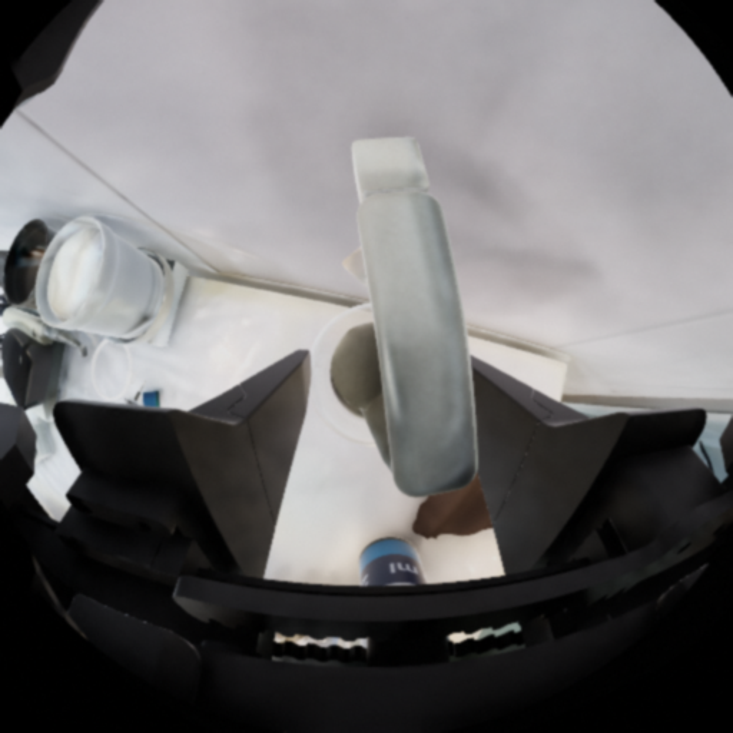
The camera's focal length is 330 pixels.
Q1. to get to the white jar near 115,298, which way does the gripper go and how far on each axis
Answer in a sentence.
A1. Getting the fingertips onto the white jar near 115,298 requires moving 0.174 m to the left, 0.009 m up and 0.077 m forward.

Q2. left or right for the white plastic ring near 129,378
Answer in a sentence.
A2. In this image, the white plastic ring sits on the gripper's left.

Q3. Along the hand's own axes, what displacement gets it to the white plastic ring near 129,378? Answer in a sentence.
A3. In gripper coordinates, the offset from the fingertips to the white plastic ring near 129,378 is 0.223 m to the left, 0.078 m down and 0.116 m forward.

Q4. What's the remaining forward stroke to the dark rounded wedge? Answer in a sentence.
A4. The approach-axis offset between the TCP and the dark rounded wedge is 0.082 m.

